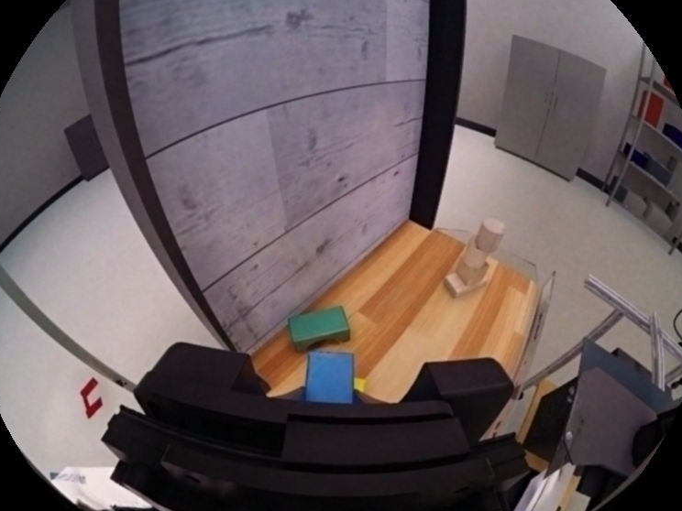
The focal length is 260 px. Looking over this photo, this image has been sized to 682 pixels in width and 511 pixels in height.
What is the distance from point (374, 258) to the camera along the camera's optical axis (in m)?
0.360

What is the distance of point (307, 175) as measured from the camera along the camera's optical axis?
0.667ft

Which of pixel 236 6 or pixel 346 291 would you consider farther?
pixel 346 291

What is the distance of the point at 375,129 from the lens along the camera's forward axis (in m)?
0.240

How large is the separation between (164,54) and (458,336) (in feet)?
1.156

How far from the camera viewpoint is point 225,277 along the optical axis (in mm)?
186

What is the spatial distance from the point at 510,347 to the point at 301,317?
0.819 ft

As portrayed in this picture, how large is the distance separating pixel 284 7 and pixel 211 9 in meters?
0.050

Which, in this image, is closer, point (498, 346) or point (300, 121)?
point (300, 121)

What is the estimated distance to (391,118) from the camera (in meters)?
0.251

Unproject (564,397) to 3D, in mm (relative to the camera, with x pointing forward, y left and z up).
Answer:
(363, -509, -323)

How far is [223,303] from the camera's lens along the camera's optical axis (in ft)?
0.641

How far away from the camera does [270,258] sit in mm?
217

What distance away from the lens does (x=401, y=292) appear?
0.317 meters

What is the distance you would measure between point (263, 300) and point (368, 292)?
136 millimetres

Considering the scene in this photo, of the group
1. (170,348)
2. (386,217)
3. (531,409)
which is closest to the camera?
(170,348)

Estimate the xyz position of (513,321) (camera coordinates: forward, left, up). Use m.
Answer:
(0.273, -0.223, -0.086)
